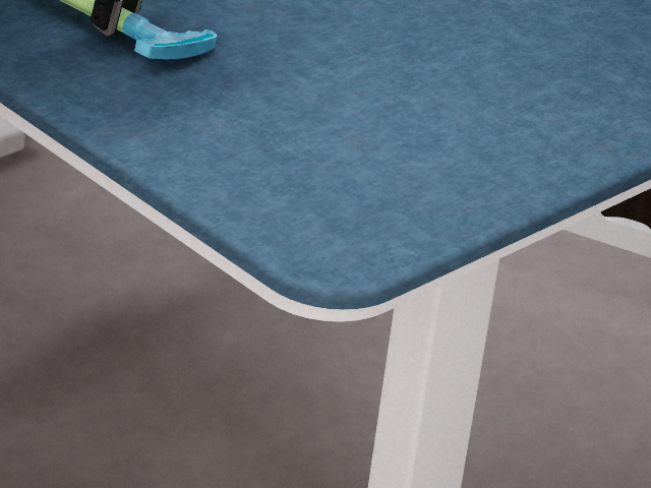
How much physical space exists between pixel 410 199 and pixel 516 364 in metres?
1.115

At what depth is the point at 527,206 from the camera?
1.989m

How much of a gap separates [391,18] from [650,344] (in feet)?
3.353

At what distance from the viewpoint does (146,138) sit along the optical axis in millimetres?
2014

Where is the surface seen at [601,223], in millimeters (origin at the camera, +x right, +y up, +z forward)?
(327, 25, 3114)

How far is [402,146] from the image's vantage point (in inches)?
80.46

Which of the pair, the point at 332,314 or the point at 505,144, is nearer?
the point at 332,314

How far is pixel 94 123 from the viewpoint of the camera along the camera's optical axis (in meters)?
2.024

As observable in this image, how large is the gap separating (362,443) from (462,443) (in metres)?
0.490

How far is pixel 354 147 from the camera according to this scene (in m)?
2.035

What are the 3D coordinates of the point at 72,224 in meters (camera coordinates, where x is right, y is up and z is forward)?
(-0.309, 0.024, 3.220)

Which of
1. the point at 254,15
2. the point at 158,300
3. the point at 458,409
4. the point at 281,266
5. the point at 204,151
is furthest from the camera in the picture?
the point at 158,300

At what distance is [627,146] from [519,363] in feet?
3.332

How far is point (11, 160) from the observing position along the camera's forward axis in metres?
3.329

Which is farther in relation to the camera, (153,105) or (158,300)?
(158,300)

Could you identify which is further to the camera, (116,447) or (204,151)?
(116,447)

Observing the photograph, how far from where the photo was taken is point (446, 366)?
2.346 metres

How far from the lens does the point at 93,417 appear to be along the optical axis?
290.0 centimetres

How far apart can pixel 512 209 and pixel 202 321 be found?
44.68 inches

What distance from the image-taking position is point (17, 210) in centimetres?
323.2

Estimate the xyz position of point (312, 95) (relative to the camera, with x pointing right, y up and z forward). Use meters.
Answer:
(-0.010, 0.119, 2.097)

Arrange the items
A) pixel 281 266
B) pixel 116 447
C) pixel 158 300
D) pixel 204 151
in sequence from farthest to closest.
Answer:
pixel 158 300, pixel 116 447, pixel 204 151, pixel 281 266

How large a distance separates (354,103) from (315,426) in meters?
0.894
